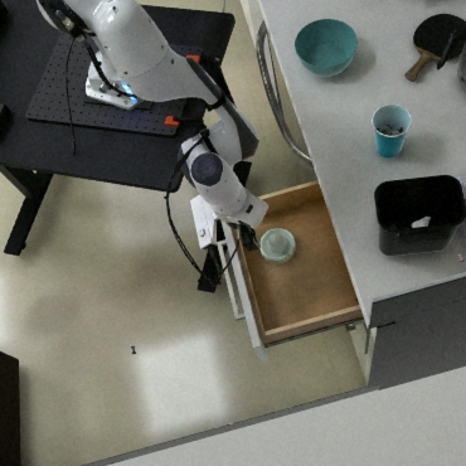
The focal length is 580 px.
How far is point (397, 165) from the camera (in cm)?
150.0
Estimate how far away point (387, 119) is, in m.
1.469
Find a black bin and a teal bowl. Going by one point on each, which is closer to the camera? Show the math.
Black bin: at (411, 208), depth ≈ 140.2 cm
Teal bowl: at (328, 51), depth ≈ 165.7 cm
Comparison: 140.2 < 165.7
Closer to the camera: black bin
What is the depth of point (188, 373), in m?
2.264
